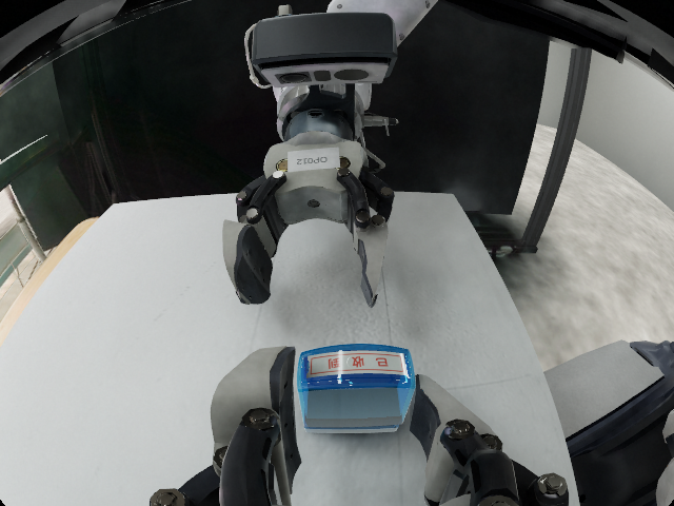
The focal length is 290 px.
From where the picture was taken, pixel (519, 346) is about 16.7 centimetres away.
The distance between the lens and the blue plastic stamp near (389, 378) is 9.6 centimetres.
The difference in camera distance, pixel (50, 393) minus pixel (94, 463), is 2.7 centimetres.
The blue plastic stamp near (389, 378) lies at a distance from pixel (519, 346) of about 13.2 centimetres.
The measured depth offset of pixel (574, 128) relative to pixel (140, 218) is 46.9 centimetres.
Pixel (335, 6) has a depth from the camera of 19.8 centimetres.
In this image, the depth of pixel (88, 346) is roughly 16.4 centimetres.
